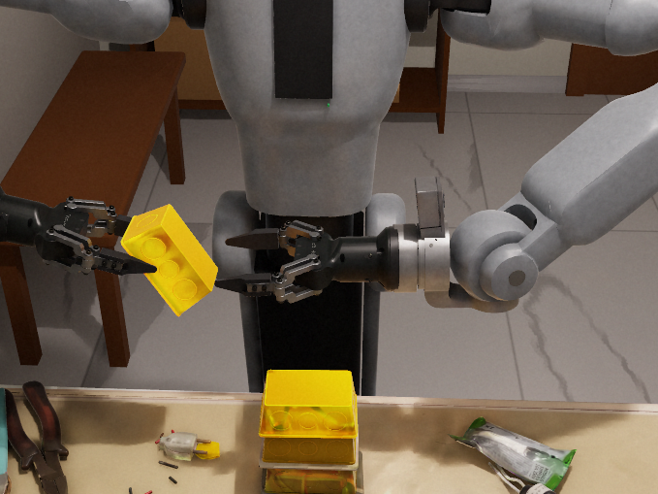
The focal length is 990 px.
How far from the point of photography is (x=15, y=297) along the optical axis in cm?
247.9

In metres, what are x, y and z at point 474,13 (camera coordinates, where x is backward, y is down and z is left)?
(-1.207, -0.283, -0.176)

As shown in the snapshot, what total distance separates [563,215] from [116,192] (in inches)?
65.12

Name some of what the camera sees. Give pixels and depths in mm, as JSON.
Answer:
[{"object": "yellow junction box", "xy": [167, 232], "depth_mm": 1038}, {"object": "large dark red handled pliers", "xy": [53, 448], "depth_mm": 1155}]

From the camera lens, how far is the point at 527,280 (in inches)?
40.49

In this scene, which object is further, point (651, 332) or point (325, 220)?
point (651, 332)

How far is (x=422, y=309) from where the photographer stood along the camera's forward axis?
280.2 cm

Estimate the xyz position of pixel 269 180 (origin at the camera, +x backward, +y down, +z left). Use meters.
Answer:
(-1.302, -0.087, 0.077)

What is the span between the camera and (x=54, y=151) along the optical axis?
8.688ft

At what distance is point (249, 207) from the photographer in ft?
4.611

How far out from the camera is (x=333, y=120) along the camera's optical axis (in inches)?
48.58

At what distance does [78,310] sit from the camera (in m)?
2.801

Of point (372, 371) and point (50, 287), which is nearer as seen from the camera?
point (372, 371)

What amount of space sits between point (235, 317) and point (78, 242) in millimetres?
1758

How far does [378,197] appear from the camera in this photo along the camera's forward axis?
55.67 inches

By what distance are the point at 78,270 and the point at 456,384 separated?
1.645 metres

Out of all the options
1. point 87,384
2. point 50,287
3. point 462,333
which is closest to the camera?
point 87,384

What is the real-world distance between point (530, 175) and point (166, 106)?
200.2 cm
